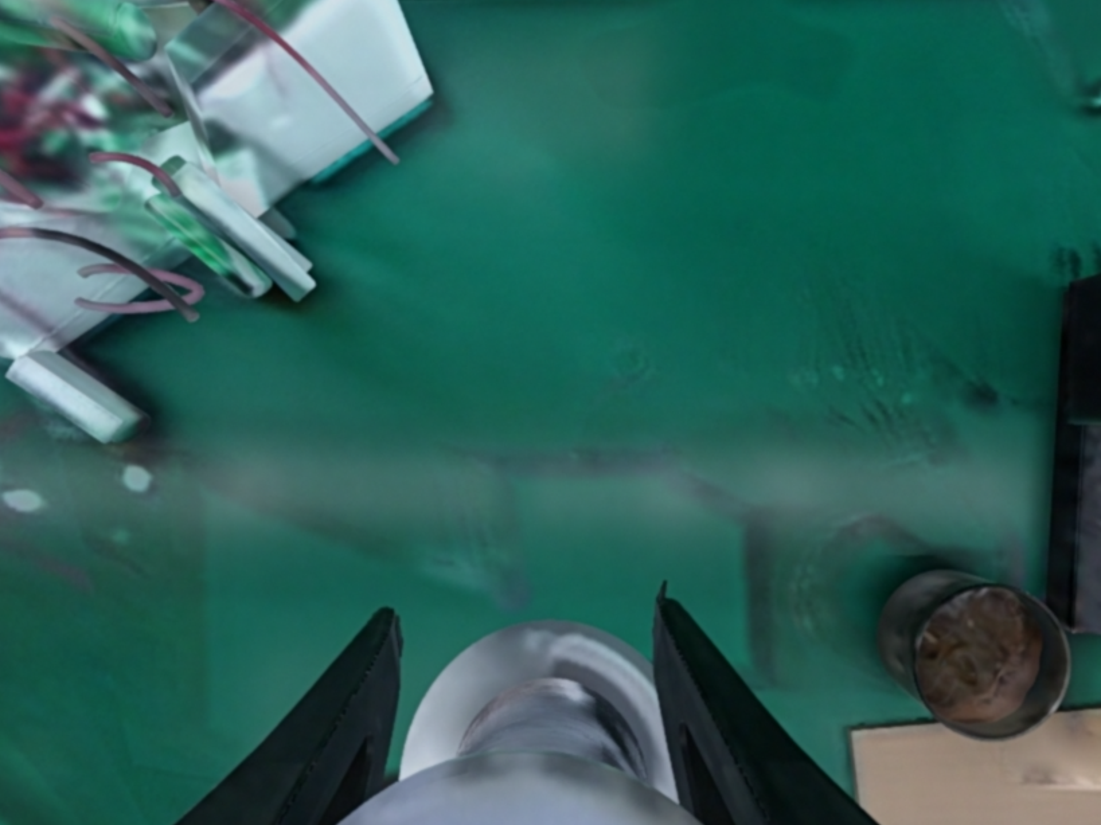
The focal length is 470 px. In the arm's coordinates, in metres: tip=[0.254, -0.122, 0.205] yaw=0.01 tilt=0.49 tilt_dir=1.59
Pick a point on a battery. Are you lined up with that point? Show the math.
Battery: at (65, 393)
Going straight down, the gripper lands at: (535, 495)
Error right in the image ≈ -0.212 m
Error up in the image ≈ 0.050 m
Image right, in the arm's axes = (cos(yaw), sin(yaw)) = (cos(0.01), sin(0.01)) = (1.000, 0.010)
Image up, in the arm's axes = (-sin(yaw), cos(yaw)) = (-0.010, 1.000)
Move = error right × image right + error up × image up = -0.212 × (1.000, 0.010) + 0.050 × (-0.010, 1.000) = (-0.212, 0.048) m
Goal = tip + move = (0.254, -0.122) + (-0.212, 0.048) = (0.042, -0.074) m
Distance to move = √((-0.212)² + 0.048²) = 0.217 m
Lined up (within 0.02 m)? 0.217 ≥ 0.02, so no
